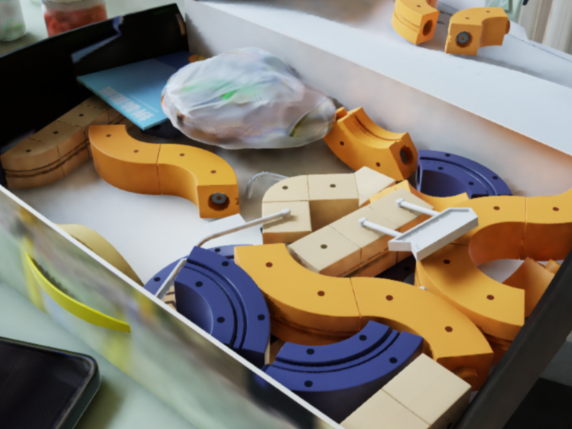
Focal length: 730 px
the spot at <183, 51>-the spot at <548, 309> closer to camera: the spot at <548, 309>
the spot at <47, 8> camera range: 75.5 centimetres
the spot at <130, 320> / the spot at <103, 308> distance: 2.8 centimetres
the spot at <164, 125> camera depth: 70.9 centimetres
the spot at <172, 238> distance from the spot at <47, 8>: 32.3 centimetres
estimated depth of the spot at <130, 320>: 44.2 centimetres
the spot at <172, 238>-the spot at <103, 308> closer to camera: the spot at <103, 308>
